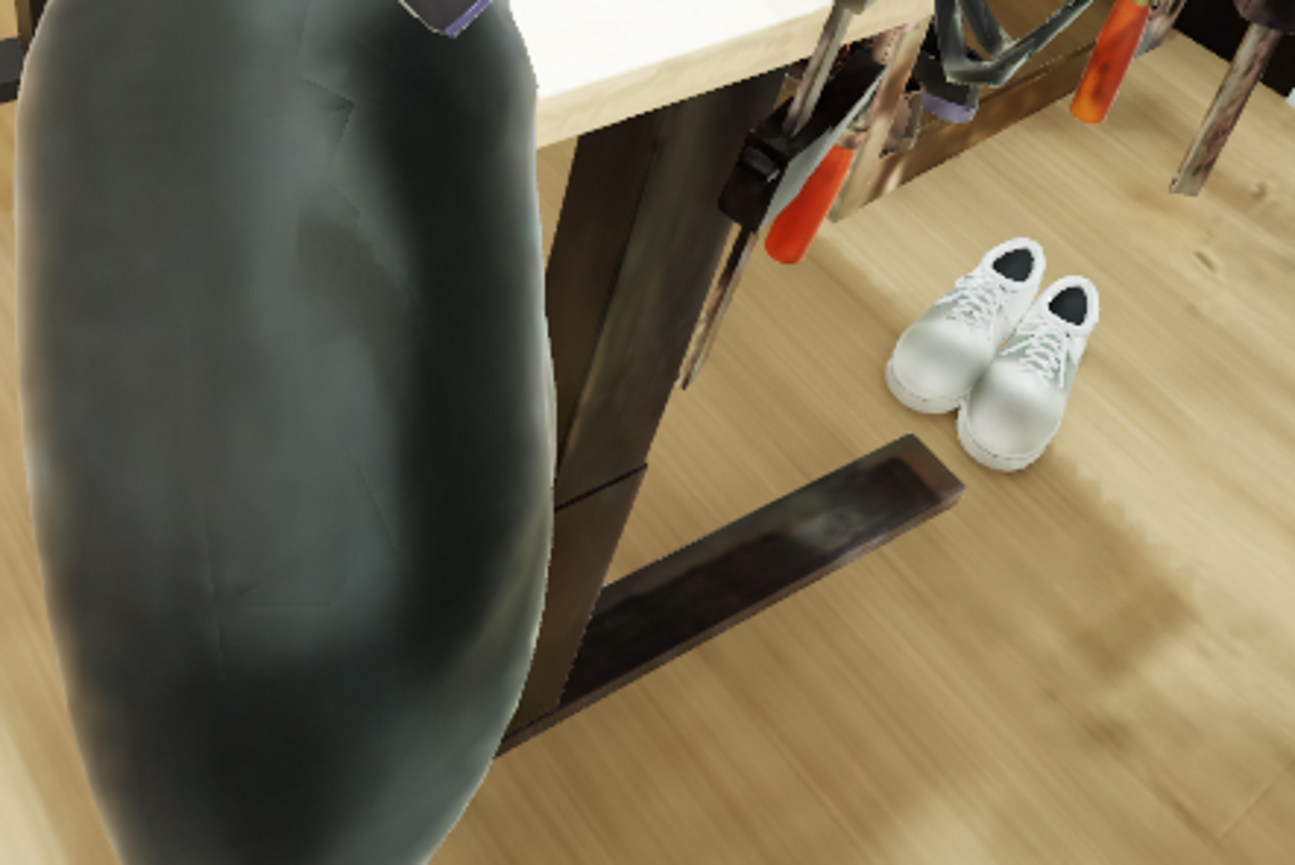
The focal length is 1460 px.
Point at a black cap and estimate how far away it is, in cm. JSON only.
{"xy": [329, 197], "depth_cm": 21.0}
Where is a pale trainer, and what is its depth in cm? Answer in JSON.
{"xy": [953, 350], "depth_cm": 152.1}
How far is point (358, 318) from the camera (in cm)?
21.1
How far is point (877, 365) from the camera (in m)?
1.570
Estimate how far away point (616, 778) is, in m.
1.203
